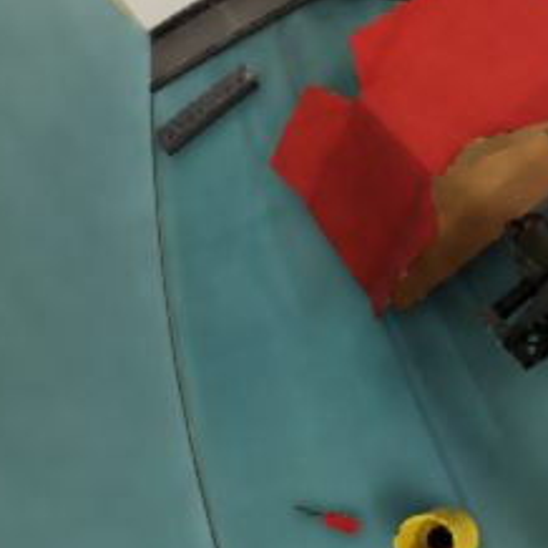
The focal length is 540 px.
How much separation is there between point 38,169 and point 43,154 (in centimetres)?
2.6

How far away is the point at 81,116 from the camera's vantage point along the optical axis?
25.90 inches

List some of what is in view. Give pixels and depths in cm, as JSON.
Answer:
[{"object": "black usb hub", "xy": [242, 89], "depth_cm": 70.8}, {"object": "yellow hollow cylinder", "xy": [431, 534], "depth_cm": 38.8}, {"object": "box", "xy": [521, 79], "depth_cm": 41.3}]

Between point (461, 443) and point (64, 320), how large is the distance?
365 mm

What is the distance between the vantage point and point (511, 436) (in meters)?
0.400

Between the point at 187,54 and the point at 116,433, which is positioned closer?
the point at 116,433

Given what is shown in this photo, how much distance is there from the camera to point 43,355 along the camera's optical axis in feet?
1.483

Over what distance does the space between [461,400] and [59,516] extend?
1.103ft

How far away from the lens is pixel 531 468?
0.382 metres

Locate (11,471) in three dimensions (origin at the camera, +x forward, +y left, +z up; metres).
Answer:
(0.362, 0.198, -0.154)

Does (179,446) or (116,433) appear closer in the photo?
(116,433)

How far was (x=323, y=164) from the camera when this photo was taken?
55.3 cm

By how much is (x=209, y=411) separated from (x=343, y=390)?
148 mm

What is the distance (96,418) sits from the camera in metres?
0.474

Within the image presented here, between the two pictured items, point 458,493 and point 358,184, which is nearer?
point 458,493

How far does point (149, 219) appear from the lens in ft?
2.275

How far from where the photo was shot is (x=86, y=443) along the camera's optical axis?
0.447 meters

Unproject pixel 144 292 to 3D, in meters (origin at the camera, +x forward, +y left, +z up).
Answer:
(0.624, 0.150, -0.026)
